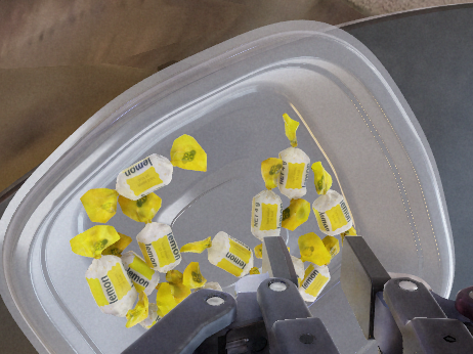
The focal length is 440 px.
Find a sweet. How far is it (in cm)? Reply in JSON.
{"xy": [260, 227], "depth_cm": 21.7}
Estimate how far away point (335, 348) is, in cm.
9.1
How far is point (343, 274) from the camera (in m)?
0.17
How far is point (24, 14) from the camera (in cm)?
80.3
